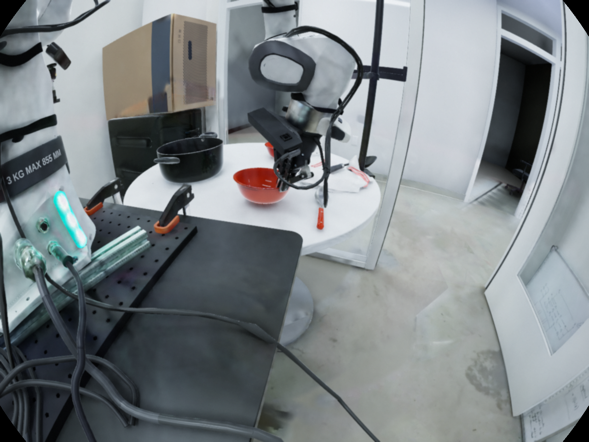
### Looking at this photo, what's the depth of the point at column 327, row 270? Measure in inches.
about 58.1 in

### Which is further into the scene, the small spoon at column 321, row 222 or the black pot at column 195, row 161?
the black pot

### depth from camera for the cardboard box at column 185, row 69
Measure in inches.
about 35.9 in

### From the viewpoint of this shot, is the white towel at column 337, row 178 under 50 in away? Reply YES or NO.
YES

### checking depth order, the point at column 301, row 271 or the point at column 187, row 113 nearer the camera?
the point at column 187, row 113

### Please tell me the depth of the point at column 410, row 318 as seen from the camera. Measure in inches.
about 45.4 in

